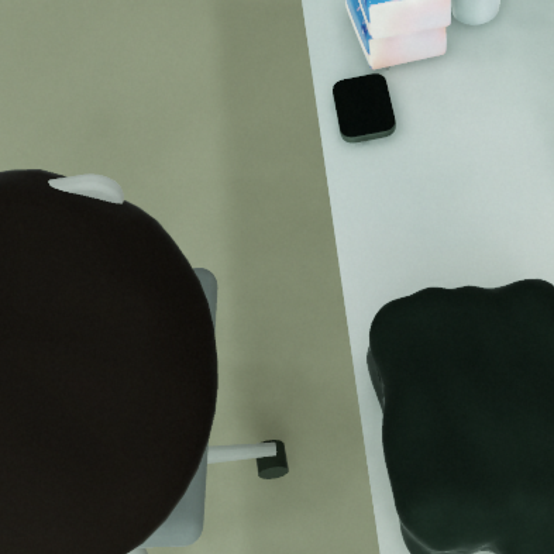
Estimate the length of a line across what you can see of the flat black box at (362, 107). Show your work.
Physical size ≈ 7.0 cm
Endpoints: (337, 113), (391, 102)
Size in the image = sqrt((391 - 337)^2 + (113 - 102)^2) = 55 px
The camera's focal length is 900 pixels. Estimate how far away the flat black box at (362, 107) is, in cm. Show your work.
Distance = focal length * physical size / size in the image = 900 * 7.0 / 55 = 114.5 cm
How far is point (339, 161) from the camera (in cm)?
111.7
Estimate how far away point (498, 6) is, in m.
1.191
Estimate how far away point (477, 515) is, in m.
0.755
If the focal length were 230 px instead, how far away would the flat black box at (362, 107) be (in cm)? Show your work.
Distance = focal length * physical size / size in the image = 230 * 7.0 / 55 = 29.3 cm
